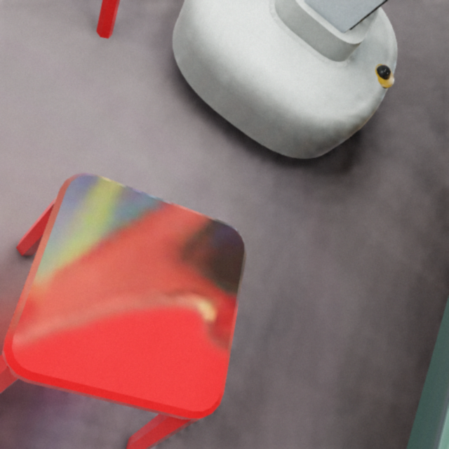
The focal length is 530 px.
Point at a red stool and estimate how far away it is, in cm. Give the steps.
Position in the image: (85, 313)
Endpoints: (26, 279), (229, 355)
Size in the image = √((229 − 26)² + (355 − 279)²) = 217 px
Real size ≈ 27.6 cm
Distance from the camera = focal length × real size / size in the image = 530 × 27.6 / 217 = 67.4 cm
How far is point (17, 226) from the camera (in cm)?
108.7
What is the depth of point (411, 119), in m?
1.758
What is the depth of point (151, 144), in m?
1.294
